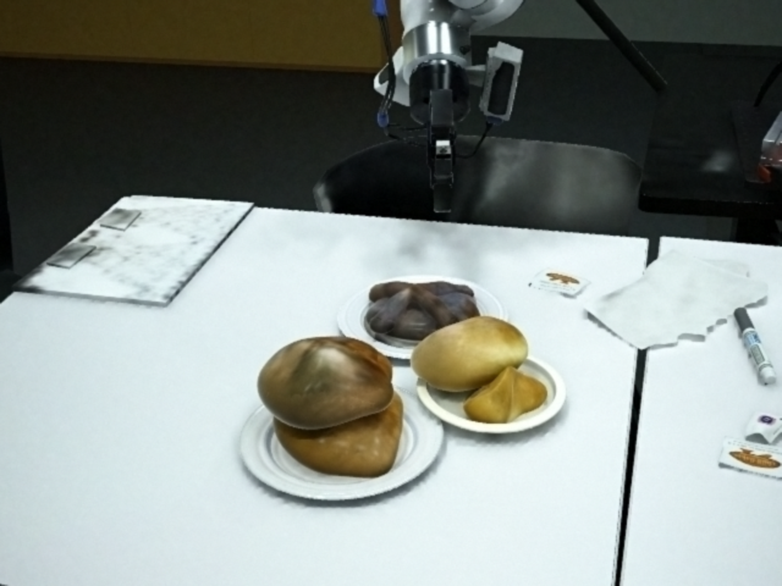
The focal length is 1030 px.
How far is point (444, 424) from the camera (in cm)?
98.8
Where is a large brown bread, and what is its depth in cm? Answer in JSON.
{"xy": [293, 397], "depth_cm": 89.5}
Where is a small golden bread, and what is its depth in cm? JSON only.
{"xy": [467, 354], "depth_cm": 98.2}
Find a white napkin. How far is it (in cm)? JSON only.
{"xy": [665, 299], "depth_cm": 118.5}
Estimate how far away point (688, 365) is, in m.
1.065
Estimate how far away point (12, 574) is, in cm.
82.5
